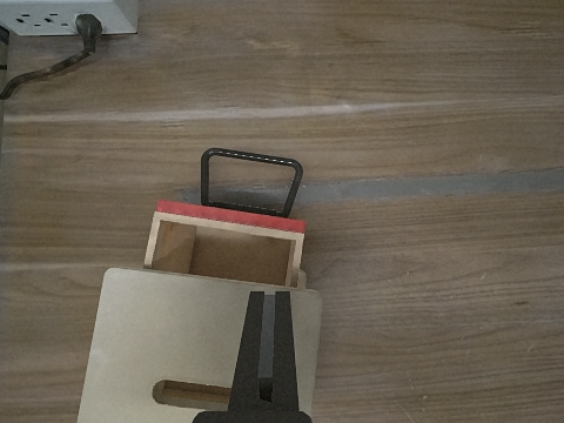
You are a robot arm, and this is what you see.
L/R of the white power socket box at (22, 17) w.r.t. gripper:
left
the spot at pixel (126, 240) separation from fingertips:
23.4cm
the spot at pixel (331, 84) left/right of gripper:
right
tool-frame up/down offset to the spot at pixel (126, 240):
6.8cm down
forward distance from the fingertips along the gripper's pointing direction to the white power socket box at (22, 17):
26.5cm
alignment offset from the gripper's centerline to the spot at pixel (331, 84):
6.4cm right / 8.0cm up
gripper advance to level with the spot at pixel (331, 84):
25.8cm
